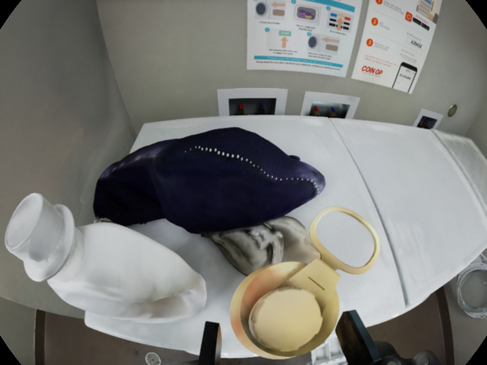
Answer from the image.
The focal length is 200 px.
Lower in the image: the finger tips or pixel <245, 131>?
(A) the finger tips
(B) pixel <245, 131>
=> (A) the finger tips
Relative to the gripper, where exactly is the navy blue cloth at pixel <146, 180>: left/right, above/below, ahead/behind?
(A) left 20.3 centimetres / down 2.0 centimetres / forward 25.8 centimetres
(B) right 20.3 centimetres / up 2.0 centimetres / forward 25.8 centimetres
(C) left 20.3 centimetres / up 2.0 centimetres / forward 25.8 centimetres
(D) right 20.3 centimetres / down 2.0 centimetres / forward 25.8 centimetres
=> (C) left 20.3 centimetres / up 2.0 centimetres / forward 25.8 centimetres
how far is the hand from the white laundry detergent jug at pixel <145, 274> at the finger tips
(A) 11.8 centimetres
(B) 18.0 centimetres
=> (A) 11.8 centimetres
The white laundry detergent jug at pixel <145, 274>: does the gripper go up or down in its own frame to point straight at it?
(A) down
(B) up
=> (A) down
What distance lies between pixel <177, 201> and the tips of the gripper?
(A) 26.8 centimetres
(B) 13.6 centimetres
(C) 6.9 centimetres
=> (A) 26.8 centimetres
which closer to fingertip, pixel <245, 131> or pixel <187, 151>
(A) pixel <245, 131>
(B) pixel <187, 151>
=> (B) pixel <187, 151>
